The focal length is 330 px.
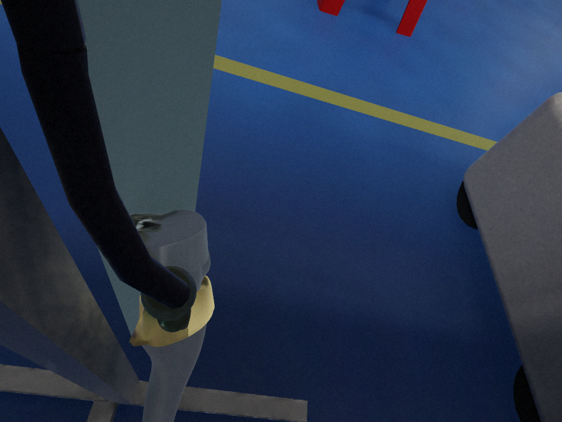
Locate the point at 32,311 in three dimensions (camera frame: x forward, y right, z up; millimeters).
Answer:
(86, -65, -26)

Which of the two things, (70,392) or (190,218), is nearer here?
(190,218)

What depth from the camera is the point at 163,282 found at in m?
0.097

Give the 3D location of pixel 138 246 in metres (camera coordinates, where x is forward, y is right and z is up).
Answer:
(0.084, -0.037, -0.009)

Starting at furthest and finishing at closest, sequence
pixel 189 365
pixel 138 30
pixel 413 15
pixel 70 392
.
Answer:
pixel 413 15
pixel 70 392
pixel 189 365
pixel 138 30

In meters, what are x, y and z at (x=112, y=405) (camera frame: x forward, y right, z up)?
(0.335, -0.173, -0.199)

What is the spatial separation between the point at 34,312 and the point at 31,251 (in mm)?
20

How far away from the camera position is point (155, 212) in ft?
0.564

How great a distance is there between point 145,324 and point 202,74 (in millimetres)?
122

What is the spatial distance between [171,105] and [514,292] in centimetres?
54.9

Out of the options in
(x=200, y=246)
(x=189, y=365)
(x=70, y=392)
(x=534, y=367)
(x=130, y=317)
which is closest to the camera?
(x=200, y=246)

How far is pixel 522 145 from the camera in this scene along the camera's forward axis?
519mm

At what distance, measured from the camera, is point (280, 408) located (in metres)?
0.376

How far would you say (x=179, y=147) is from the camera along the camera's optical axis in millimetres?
136

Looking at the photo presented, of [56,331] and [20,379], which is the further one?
[20,379]

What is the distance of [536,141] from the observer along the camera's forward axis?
49.6cm

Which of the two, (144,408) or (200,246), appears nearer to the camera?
(200,246)

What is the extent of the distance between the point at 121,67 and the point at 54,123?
0.054 m

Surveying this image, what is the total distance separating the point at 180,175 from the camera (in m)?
0.151

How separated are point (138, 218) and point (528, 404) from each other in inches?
22.01

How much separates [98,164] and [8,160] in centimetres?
1.6

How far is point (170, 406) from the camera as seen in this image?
190 millimetres

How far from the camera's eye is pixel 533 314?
444 millimetres
